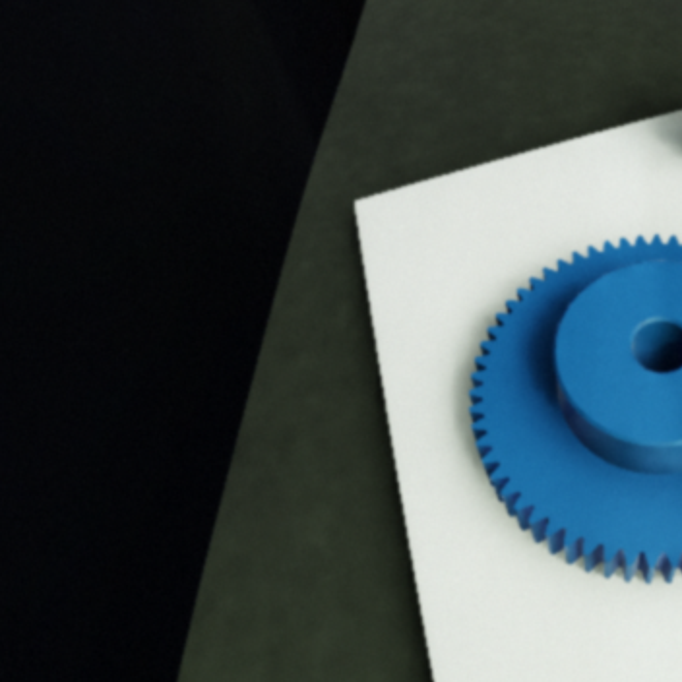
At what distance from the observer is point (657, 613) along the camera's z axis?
0.098 meters

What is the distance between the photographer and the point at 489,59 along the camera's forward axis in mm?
196

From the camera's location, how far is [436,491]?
122 mm

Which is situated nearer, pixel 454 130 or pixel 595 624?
pixel 595 624

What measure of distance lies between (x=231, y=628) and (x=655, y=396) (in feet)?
0.273

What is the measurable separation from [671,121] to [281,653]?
0.141m

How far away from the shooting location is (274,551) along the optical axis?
0.433 feet

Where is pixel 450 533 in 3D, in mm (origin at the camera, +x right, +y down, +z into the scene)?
(17, 32, 117)

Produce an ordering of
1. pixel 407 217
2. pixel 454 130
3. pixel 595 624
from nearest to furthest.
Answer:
1. pixel 595 624
2. pixel 407 217
3. pixel 454 130

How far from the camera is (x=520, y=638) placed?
104mm

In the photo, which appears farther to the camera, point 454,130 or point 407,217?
point 454,130

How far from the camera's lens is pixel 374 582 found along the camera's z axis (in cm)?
12.3

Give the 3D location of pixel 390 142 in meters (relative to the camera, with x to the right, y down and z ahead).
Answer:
(0.013, -0.052, 0.187)

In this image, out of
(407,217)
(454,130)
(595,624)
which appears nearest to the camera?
(595,624)

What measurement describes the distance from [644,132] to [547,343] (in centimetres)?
6.8

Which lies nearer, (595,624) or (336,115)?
(595,624)

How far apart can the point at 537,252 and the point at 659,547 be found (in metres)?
0.069

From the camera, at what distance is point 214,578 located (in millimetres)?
132

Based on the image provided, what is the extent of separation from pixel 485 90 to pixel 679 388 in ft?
0.392

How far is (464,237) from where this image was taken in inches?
5.98

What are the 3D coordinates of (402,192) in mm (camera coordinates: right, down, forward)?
(14, -34, 165)

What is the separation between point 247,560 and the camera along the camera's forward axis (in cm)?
13.2

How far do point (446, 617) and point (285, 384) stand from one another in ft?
0.203
